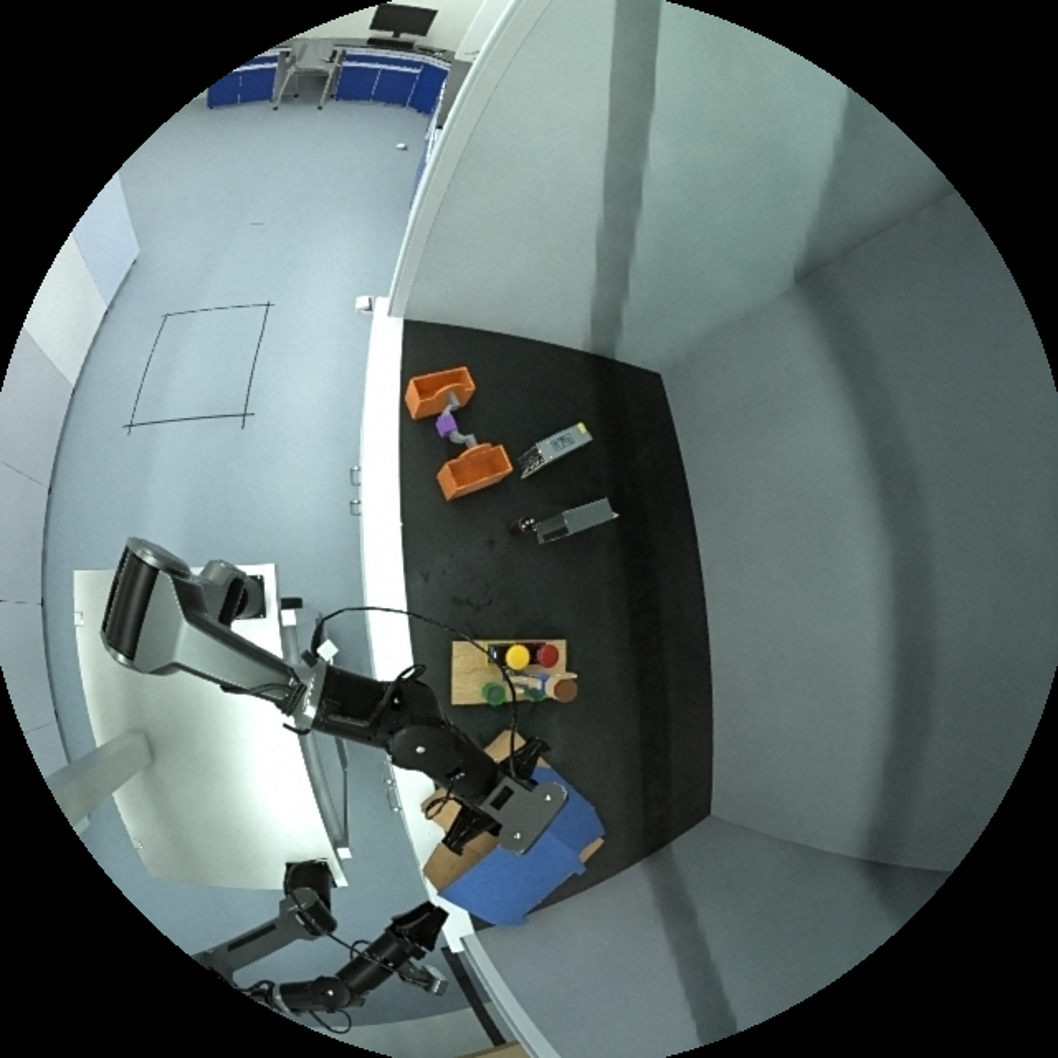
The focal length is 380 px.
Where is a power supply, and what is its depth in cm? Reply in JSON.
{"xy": [561, 448], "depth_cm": 66.6}
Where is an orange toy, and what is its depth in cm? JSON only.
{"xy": [427, 390], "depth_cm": 66.5}
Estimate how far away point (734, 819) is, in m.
0.73
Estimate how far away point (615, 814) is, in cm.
67.5
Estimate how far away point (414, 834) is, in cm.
49.6
